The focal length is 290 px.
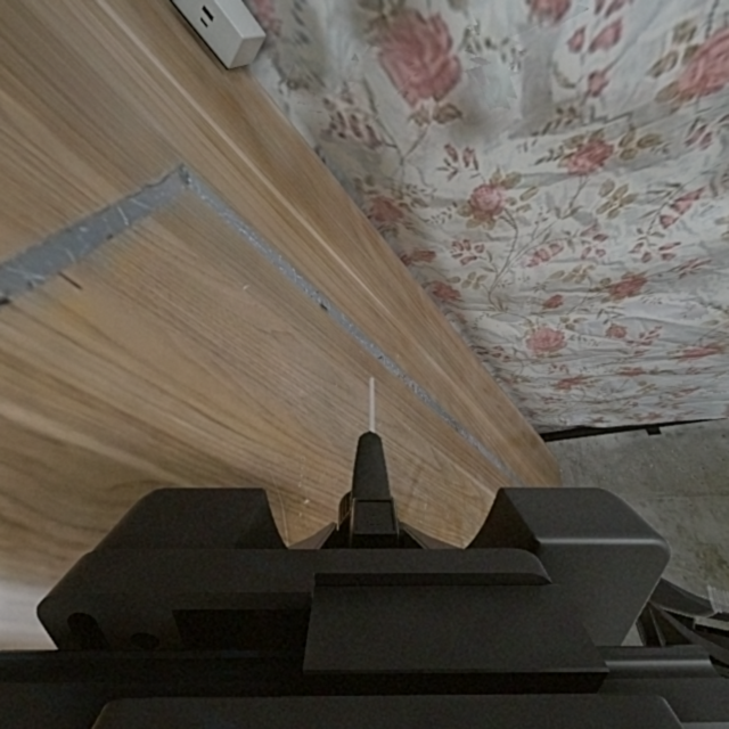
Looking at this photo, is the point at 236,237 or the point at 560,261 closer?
the point at 236,237

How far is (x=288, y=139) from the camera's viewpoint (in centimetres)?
43.3

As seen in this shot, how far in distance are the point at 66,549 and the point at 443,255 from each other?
57.4cm

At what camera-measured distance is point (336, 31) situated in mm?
350

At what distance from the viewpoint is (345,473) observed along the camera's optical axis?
31.0cm

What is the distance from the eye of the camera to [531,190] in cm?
42.3

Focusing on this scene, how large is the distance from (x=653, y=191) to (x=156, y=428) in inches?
25.76

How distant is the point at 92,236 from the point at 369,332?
0.990 feet

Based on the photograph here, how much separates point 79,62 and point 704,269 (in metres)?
0.84

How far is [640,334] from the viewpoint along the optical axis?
0.60 metres

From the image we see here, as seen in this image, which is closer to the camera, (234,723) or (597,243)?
(234,723)

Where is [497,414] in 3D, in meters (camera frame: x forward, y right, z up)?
(0.735, 0.334, -0.125)

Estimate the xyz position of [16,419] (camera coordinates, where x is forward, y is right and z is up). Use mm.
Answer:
(155, -185, -29)

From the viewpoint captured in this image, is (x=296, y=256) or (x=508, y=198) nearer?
(x=296, y=256)

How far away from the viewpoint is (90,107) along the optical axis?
23.5 cm

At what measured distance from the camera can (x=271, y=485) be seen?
0.809 ft

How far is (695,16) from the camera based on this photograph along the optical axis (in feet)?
0.91
